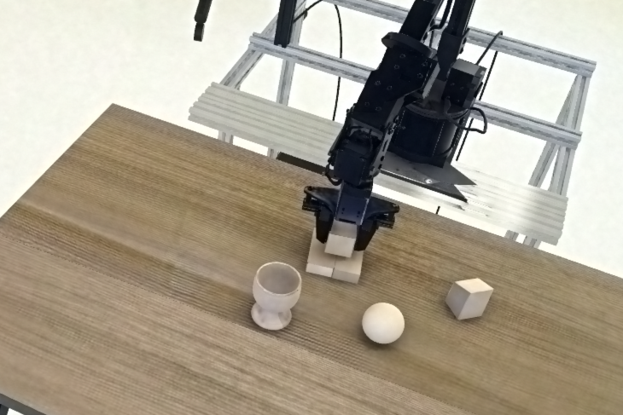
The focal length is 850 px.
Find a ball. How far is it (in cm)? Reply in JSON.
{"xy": [382, 324], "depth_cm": 85.8}
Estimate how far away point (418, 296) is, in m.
0.938
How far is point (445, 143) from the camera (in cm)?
108.3
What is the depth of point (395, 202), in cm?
105.4
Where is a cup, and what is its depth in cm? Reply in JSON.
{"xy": [269, 281], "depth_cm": 88.9}
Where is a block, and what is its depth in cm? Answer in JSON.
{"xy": [470, 296], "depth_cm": 88.9}
